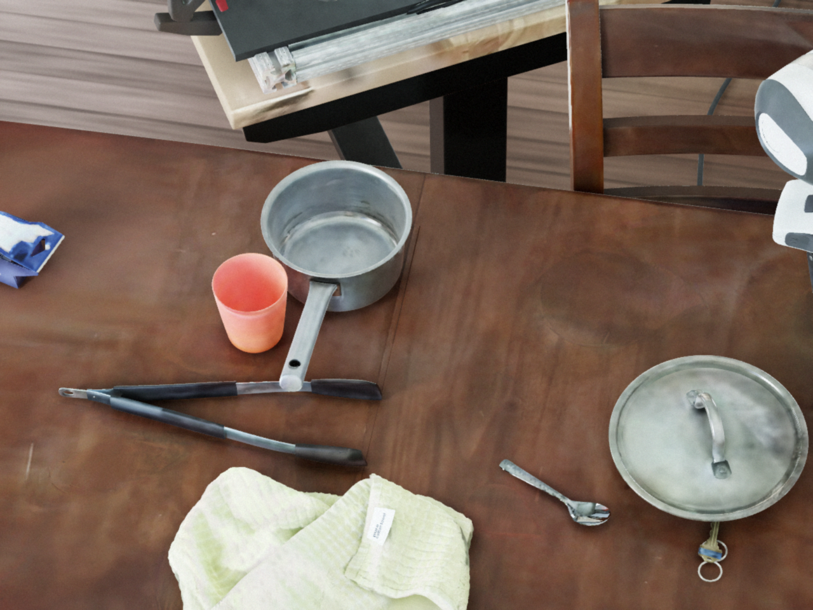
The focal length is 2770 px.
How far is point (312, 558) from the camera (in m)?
2.604
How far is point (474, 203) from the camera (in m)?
2.936
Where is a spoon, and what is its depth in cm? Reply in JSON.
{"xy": [601, 513], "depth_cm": 267.8}
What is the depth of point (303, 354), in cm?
269.3
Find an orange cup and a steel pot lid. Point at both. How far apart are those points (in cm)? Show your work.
Orange cup: pixel (253, 323), depth ≈ 276.5 cm
Steel pot lid: pixel (718, 427), depth ≈ 265.2 cm
Gap in the image plane ≈ 46.3 cm
Depth gap = 276.5 − 265.2 = 11.3 cm
Distance = √(gap in the image plane² + depth gap²) = √(46.3² + 11.3²) = 47.7 cm
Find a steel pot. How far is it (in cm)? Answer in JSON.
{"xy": [317, 208], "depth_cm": 290.6}
